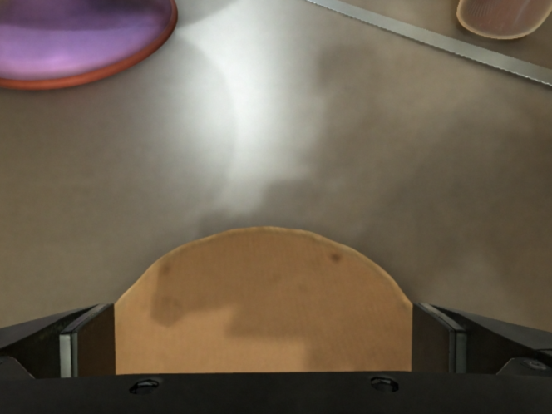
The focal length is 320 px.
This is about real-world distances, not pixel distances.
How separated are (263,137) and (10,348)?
0.672 ft

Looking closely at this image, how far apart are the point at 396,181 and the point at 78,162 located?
0.228 meters

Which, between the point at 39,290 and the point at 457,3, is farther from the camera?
the point at 457,3

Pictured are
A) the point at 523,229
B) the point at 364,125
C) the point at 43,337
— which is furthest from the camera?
the point at 364,125

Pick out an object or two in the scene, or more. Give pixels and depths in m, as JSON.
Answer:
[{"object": "white purple turntable", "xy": [49, 15], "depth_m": 0.281}]

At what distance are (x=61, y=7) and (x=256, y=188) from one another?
0.827 ft

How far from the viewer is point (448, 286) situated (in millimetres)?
184

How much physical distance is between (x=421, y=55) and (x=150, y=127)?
0.844 feet

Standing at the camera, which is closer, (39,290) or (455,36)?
(39,290)

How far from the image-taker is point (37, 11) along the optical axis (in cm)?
27.9

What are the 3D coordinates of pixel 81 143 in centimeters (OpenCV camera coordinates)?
(-14.8, -4.8, 23.8)

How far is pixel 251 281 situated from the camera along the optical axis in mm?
151

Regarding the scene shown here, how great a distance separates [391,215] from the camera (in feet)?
0.687

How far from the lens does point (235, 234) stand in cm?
16.3

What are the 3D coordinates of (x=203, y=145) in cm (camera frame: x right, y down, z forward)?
(-5.5, -4.6, 23.9)

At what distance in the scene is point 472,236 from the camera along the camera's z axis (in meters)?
0.203

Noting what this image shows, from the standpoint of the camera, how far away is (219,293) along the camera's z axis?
0.147 m

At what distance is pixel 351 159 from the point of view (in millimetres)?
236
